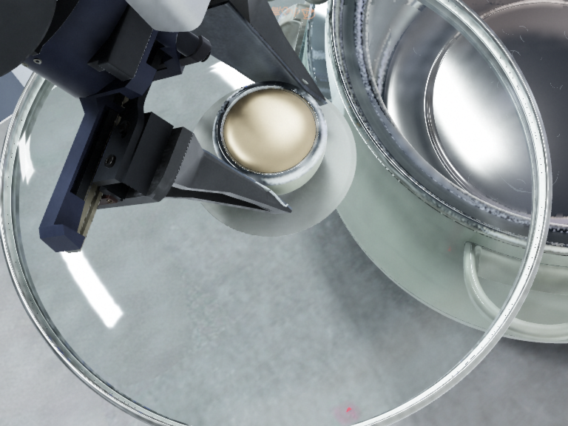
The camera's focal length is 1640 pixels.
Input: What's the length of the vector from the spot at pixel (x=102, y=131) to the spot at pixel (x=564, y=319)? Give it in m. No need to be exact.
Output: 0.29 m.
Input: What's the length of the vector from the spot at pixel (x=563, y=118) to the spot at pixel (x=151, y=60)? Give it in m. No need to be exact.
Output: 0.32 m.
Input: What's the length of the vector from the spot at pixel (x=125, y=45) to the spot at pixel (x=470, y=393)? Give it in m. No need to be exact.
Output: 0.34 m.
